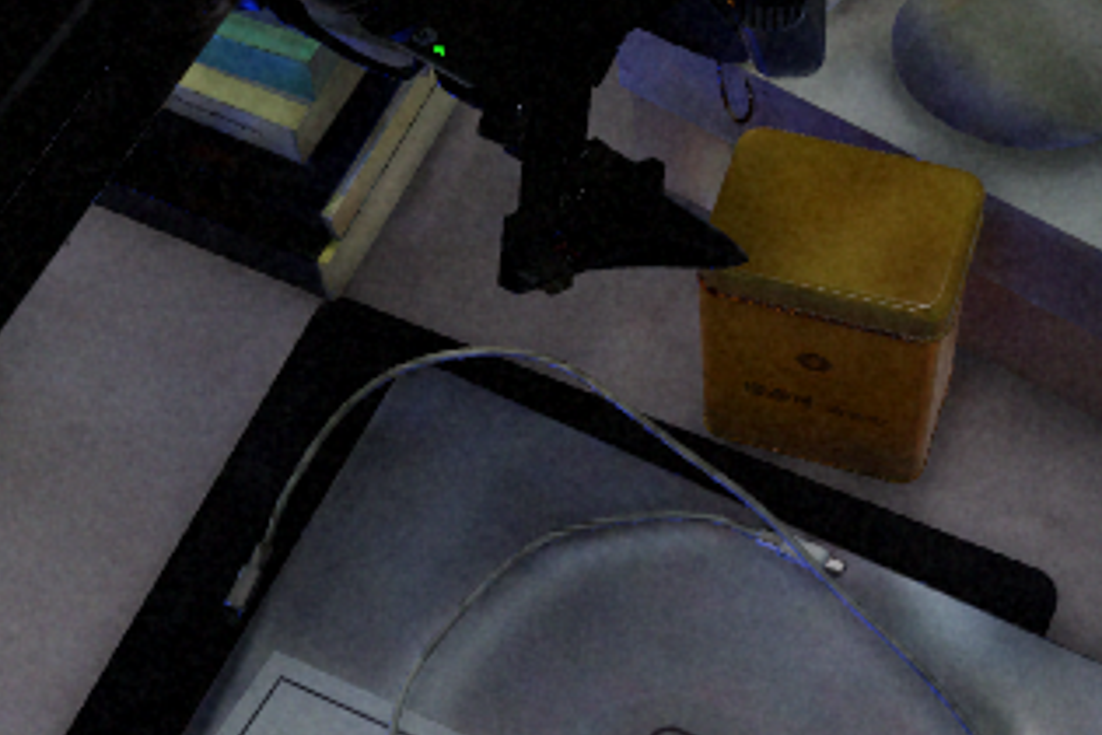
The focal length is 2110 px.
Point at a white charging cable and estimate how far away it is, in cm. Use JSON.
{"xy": [823, 565], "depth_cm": 76.0}
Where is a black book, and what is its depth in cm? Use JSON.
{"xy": [330, 267], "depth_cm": 86.3}
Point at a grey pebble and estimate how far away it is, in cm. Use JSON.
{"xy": [1012, 33], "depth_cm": 70.9}
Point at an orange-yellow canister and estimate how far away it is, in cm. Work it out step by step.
Position in the image: (858, 407)
Opposite edges: (703, 365), (947, 394)
Size in pixels = sqrt((947 - 703)**2 + (394 - 365)**2) = 246 px
Actual size ~ 9.3 cm
Distance = focal length * actual size / size in pixels = 2110 * 9.3 / 246 = 79.8 cm
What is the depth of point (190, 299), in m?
0.90
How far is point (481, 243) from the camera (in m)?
0.89
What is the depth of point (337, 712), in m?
0.76
